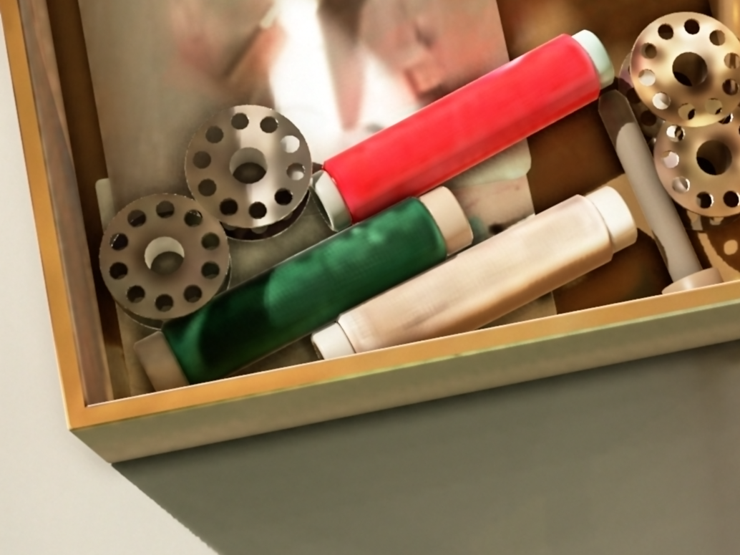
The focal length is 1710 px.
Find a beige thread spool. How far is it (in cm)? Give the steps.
Position in the image: (521, 268)
Edges: (459, 254), (492, 320)
Size in the image = sqrt((492 - 459)**2 + (320 - 254)**2) = 74 px
Real size ~ 1.2 cm
Distance from the camera = focal length * real size / size in the image = 1710 * 1.2 / 74 = 27.7 cm
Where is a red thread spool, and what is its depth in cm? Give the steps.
Position in the image: (547, 97)
Edges: (317, 206), (607, 52)
Size in the image = sqrt((607 - 317)**2 + (206 - 52)**2) = 328 px
Real size ~ 5.6 cm
Distance from the camera = focal length * real size / size in the image = 1710 * 5.6 / 328 = 29.2 cm
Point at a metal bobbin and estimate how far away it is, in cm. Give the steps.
Position in the image: (156, 295)
Edges: (106, 287), (221, 226)
Size in the image = sqrt((221 - 106)**2 + (287 - 226)**2) = 130 px
Real size ~ 2.1 cm
Distance from the camera = focal length * real size / size in the image = 1710 * 2.1 / 130 = 27.6 cm
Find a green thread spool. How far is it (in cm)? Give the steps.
Position in the image: (278, 309)
Edges: (147, 374), (463, 211)
Size in the image = sqrt((463 - 147)**2 + (374 - 211)**2) = 356 px
Real size ~ 5.8 cm
Distance from the camera = focal length * real size / size in the image = 1710 * 5.8 / 356 = 27.9 cm
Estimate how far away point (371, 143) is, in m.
0.284
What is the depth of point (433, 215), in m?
0.282
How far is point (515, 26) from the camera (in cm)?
30.4
